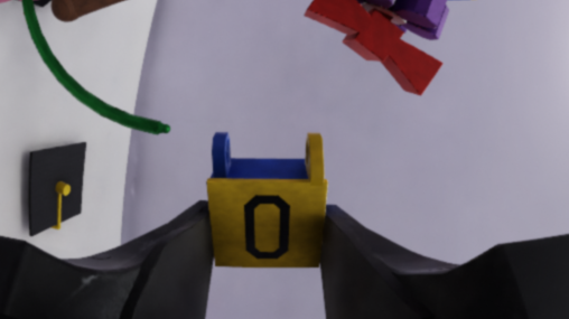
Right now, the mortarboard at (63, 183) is 34 cm from the gripper tips.
